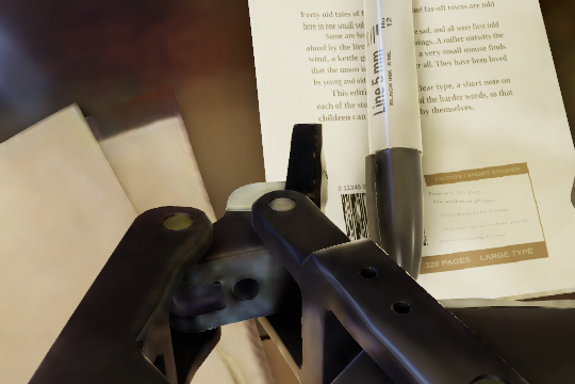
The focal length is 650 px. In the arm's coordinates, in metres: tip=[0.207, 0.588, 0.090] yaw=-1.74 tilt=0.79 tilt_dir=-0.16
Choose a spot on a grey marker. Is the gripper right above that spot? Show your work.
Grey marker: at (388, 16)
Where the gripper would land: (411, 213)
Offset right in the picture ~ -0.008 m
Offset up in the picture ~ 0.080 m
Picture right, in the arm's axes = (cos(yaw), sin(yaw)) = (cos(-1.74), sin(-1.74)) = (-0.168, -0.986)
Picture up, in the arm's axes = (-sin(yaw), cos(yaw)) = (0.986, -0.168)
Move = offset right * picture right + offset up * picture up = -0.008 * (-0.168, -0.986) + 0.080 * (0.986, -0.168) = (0.080, -0.006) m
Target = tip + move = (0.207, 0.588) + (0.080, -0.006) = (0.287, 0.582) m
Length of the move = sqrt(0.080**2 + (-0.006)**2) = 0.080 m
Lined up (within 0.02 m)? 0.080 >= 0.02, so no
